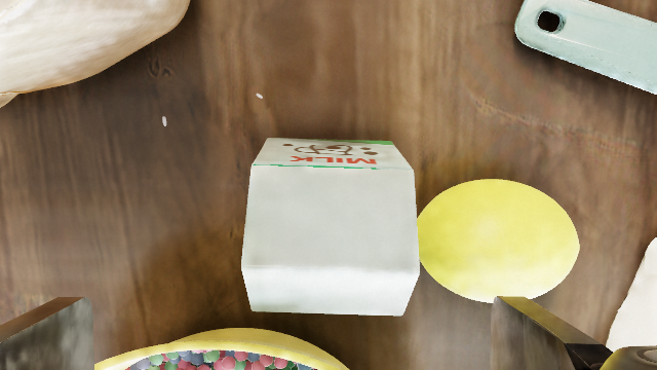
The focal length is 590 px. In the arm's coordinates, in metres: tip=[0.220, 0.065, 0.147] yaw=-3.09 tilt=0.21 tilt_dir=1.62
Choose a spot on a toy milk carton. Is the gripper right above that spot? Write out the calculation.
Toy milk carton: pixel (355, 231)
Where the gripper would land: (304, 245)
Offset right in the picture ~ 0.015 m
Offset up in the picture ~ 0.003 m
Picture right, in the arm's axes = (cos(yaw), sin(yaw)) = (cos(-3.09), sin(-3.09)) = (-0.999, -0.052)
Picture up, in the arm's axes = (-sin(yaw), cos(yaw)) = (0.052, -0.999)
Move = offset right * picture right + offset up * picture up = 0.015 * (-0.999, -0.052) + 0.003 * (0.052, -0.999) = (-0.015, -0.004) m
New position = tip + move = (0.220, 0.065) + (-0.015, -0.004) = (0.205, 0.061) m
Length of the move = sqrt((-0.015)**2 + (-0.004)**2) = 0.016 m
Lined up (within 0.02 m)? 0.016 < 0.02, so yes
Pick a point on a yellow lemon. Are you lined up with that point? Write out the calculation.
Yellow lemon: pixel (495, 241)
Where the gripper would land: (304, 245)
Offset right in the picture ~ 0.064 m
Offset up in the picture ~ -0.008 m
Picture right, in the arm's axes = (cos(yaw), sin(yaw)) = (cos(-3.09), sin(-3.09)) = (-0.999, -0.052)
Picture up, in the arm's axes = (-sin(yaw), cos(yaw)) = (0.052, -0.999)
Move = offset right * picture right + offset up * picture up = 0.064 * (-0.999, -0.052) + (-0.008) * (0.052, -0.999) = (-0.064, 0.005) m
New position = tip + move = (0.220, 0.065) + (-0.064, 0.005) = (0.156, 0.070) m
Length of the move = sqrt((-0.064)**2 + 0.005**2) = 0.064 m
Lined up (within 0.02 m)? 0.064 >= 0.02, so no
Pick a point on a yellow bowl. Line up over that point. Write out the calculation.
Yellow bowl: pixel (301, 352)
Where the gripper would land: (304, 245)
Offset right in the picture ~ -0.002 m
Offset up in the picture ~ -0.046 m
Picture right, in the arm's axes = (cos(yaw), sin(yaw)) = (cos(-3.09), sin(-3.09)) = (-0.999, -0.052)
Picture up, in the arm's axes = (-sin(yaw), cos(yaw)) = (0.052, -0.999)
Move = offset right * picture right + offset up * picture up = -0.002 * (-0.999, -0.052) + (-0.046) * (0.052, -0.999) = (0.000, 0.046) m
New position = tip + move = (0.220, 0.065) + (0.000, 0.046) = (0.220, 0.111) m
Length of the move = sqrt(0.000**2 + 0.046**2) = 0.046 m
Lined up already (within 0.02 m)? 0.046 >= 0.02, so no
